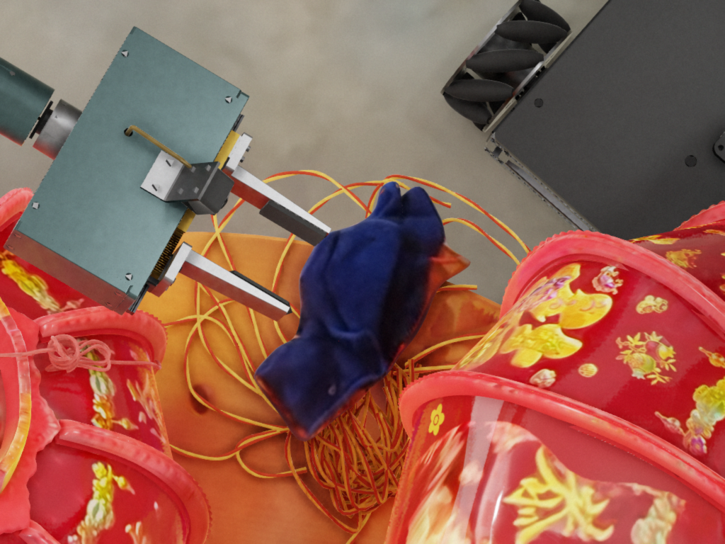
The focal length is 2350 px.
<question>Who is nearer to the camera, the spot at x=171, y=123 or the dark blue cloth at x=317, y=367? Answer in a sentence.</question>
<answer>It's the spot at x=171, y=123.</answer>
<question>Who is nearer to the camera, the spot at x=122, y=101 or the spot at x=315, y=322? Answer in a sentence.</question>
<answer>It's the spot at x=122, y=101.</answer>
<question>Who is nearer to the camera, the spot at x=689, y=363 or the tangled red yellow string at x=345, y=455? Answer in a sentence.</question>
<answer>It's the spot at x=689, y=363.</answer>
